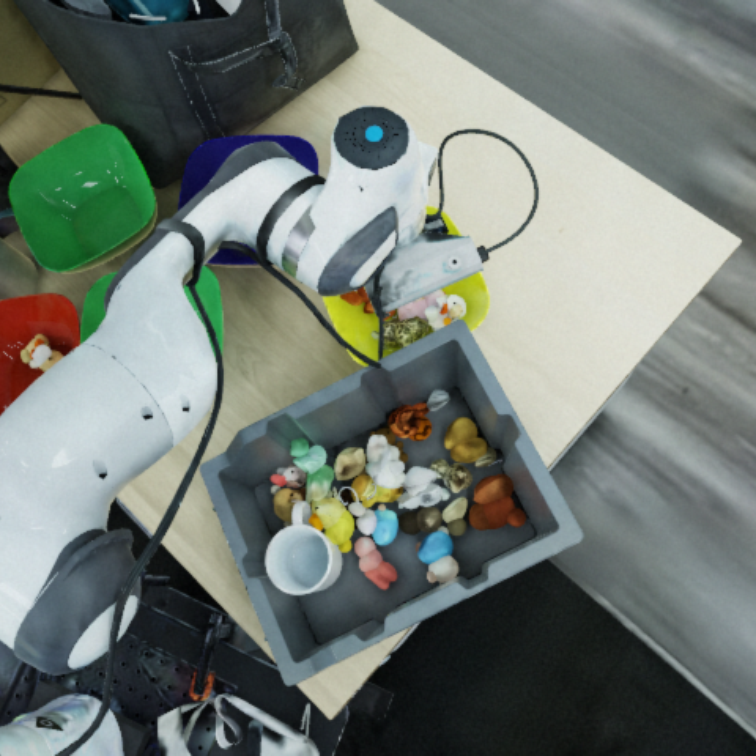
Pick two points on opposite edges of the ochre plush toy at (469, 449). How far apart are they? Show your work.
Actual span ~ 6.6 cm
Edges: (450, 423), (482, 466)
Apparent span = sqrt((482 - 450)**2 + (466 - 423)**2) = 54 px
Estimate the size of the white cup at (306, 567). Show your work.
Actual span ~ 8.6 cm
Edges: (281, 529), (322, 590)
Apparent span = sqrt((322 - 281)**2 + (590 - 529)**2) = 73 px
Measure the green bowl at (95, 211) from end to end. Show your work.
Actual span ~ 19.5 cm
Edges: (22, 231), (144, 170)
Apparent span = sqrt((144 - 22)**2 + (231 - 170)**2) = 136 px
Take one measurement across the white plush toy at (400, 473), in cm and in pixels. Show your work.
Actual span ~ 8.2 cm
Edges: (367, 450), (421, 489)
Apparent span = sqrt((421 - 367)**2 + (489 - 450)**2) = 67 px
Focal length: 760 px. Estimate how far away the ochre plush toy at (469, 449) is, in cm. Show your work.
Depth = focal length * actual span / apparent span = 760 * 6.6 / 54 = 92.9 cm
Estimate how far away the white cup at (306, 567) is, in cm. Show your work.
Depth = focal length * actual span / apparent span = 760 * 8.6 / 73 = 89.5 cm
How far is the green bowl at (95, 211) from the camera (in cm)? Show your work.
Depth = focal length * actual span / apparent span = 760 * 19.5 / 136 = 109.0 cm
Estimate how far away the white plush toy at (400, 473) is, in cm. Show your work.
Depth = focal length * actual span / apparent span = 760 * 8.2 / 67 = 93.0 cm
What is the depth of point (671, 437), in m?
1.805
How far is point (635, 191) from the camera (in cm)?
104.8
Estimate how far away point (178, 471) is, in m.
1.039
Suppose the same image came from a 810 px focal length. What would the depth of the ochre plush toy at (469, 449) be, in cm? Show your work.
Depth = focal length * actual span / apparent span = 810 * 6.6 / 54 = 99.0 cm
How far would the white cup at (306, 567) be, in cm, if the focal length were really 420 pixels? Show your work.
Depth = focal length * actual span / apparent span = 420 * 8.6 / 73 = 49.5 cm
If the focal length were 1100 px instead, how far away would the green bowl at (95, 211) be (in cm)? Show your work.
Depth = focal length * actual span / apparent span = 1100 * 19.5 / 136 = 157.7 cm
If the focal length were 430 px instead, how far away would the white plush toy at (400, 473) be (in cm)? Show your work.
Depth = focal length * actual span / apparent span = 430 * 8.2 / 67 = 52.6 cm
